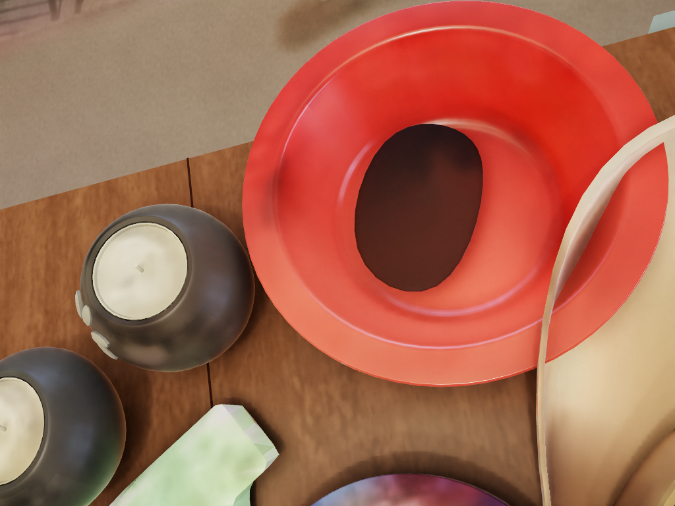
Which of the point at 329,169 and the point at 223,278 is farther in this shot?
the point at 329,169

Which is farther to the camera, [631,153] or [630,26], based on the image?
[630,26]

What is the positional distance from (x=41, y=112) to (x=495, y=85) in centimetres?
141.5

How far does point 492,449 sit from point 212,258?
0.123m

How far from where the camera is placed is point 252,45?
137.0 cm

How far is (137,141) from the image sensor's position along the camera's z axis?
135.6 centimetres

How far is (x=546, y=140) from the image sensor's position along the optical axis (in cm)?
25.7

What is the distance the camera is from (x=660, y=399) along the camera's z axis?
224mm

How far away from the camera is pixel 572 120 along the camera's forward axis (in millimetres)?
241

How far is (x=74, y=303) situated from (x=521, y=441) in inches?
8.01

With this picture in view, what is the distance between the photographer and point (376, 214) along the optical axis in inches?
10.23

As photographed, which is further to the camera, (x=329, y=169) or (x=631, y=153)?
(x=329, y=169)

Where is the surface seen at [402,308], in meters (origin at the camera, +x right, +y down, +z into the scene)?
(0.026, 0.022, 0.256)

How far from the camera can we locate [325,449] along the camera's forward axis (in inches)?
9.83

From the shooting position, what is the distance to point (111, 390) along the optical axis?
245 mm

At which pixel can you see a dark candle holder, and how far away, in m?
(214, 327), 0.234 m

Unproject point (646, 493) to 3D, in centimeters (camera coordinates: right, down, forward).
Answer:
(9.4, 7.3, 19.8)
